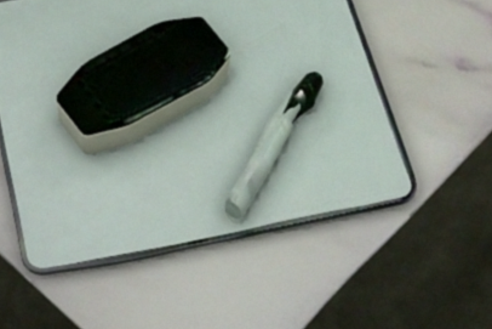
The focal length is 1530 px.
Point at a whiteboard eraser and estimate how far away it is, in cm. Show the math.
Location: (175, 80)
Endpoints: (64, 127), (220, 40)
Apparent size = √((220 - 64)² + (127 - 40)²) = 179 px
Actual size ≈ 11.9 cm
Distance from the camera = focal length · actual size / apparent size = 1530 · 11.9 / 179 = 101.7 cm
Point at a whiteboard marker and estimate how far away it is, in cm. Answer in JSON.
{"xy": [272, 136], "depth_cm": 99.4}
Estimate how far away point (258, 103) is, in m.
1.030
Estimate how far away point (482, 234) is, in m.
1.797
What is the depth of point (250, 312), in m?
0.939
